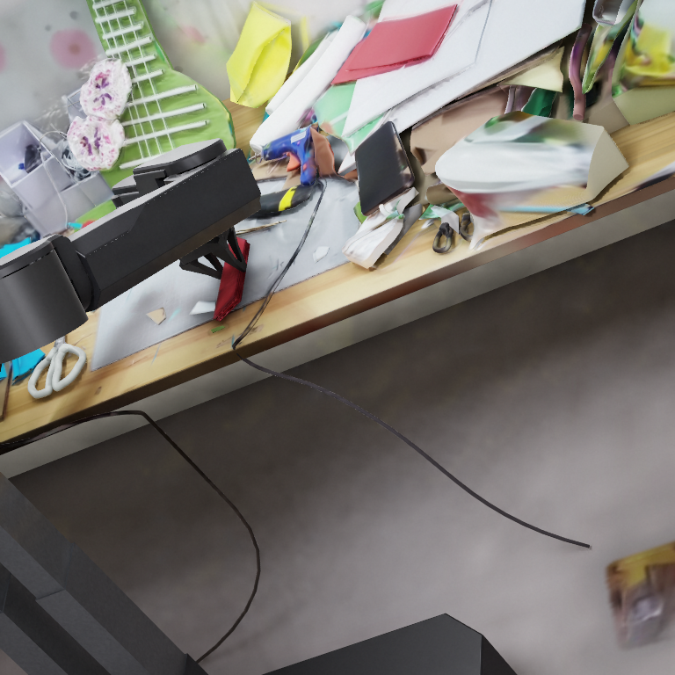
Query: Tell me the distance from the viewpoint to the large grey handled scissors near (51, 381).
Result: 3.58 metres
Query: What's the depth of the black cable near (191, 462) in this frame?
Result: 3.58 metres
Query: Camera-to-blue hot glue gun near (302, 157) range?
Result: 3.58 metres
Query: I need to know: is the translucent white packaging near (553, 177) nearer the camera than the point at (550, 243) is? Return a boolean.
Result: true
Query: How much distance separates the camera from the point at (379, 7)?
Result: 3.72 metres
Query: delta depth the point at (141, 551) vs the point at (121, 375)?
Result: 0.90 metres
